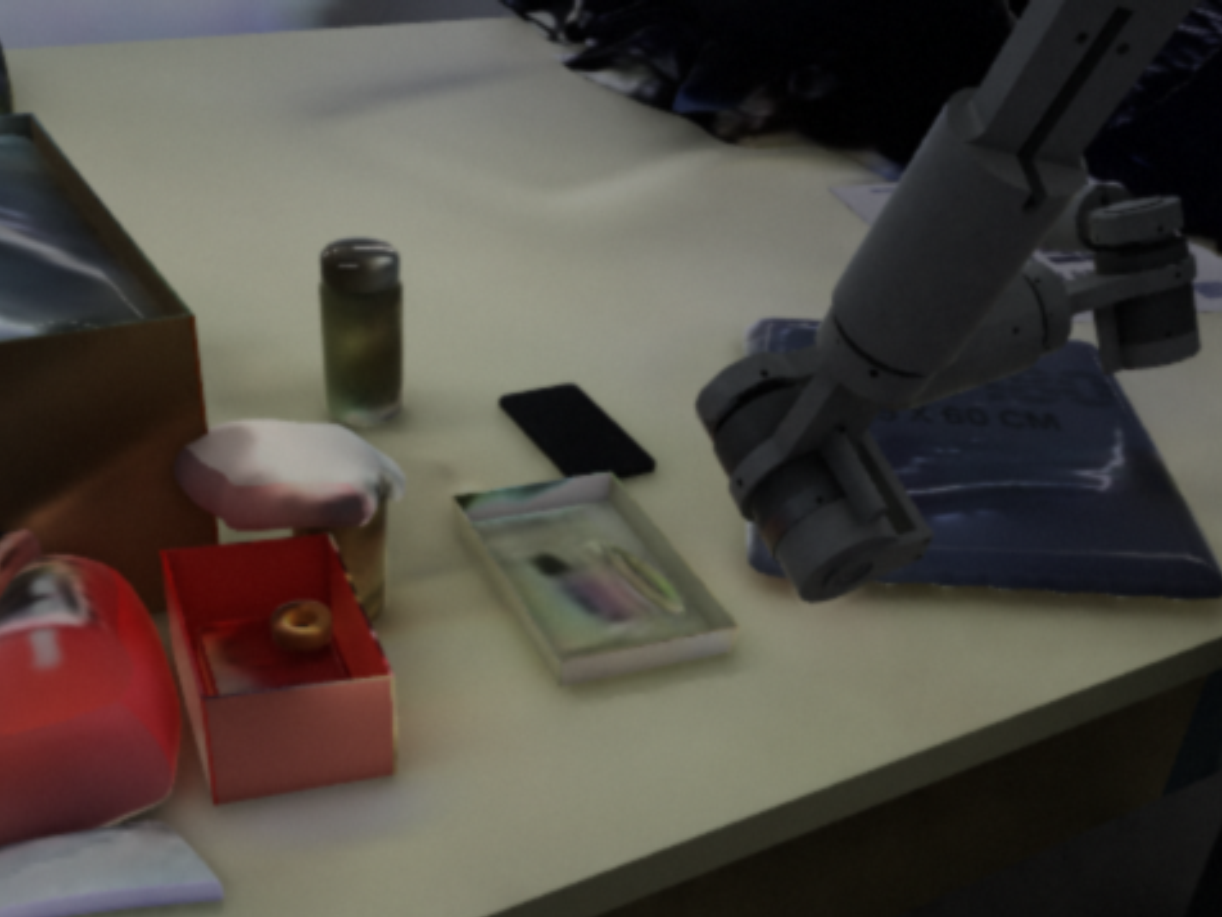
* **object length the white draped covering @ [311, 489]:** 15.8 centimeters
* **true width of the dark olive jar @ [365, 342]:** 6.9 centimeters
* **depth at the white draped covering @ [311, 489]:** 97.0 centimeters
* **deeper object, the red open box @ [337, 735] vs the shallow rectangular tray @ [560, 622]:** the shallow rectangular tray
